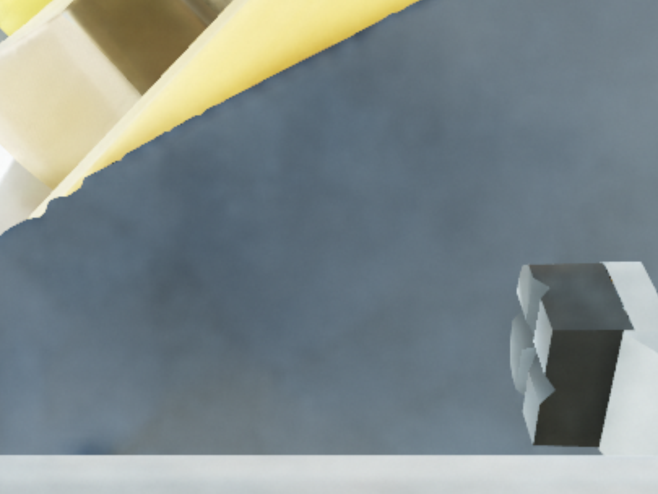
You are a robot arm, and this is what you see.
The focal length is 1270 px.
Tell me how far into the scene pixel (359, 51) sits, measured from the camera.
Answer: 0.33 m
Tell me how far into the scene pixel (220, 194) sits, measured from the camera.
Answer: 0.34 m
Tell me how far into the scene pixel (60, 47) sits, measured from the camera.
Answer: 0.65 m
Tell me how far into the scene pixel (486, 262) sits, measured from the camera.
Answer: 0.34 m
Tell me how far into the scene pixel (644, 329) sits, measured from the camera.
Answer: 0.15 m
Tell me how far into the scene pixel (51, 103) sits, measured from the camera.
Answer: 0.66 m
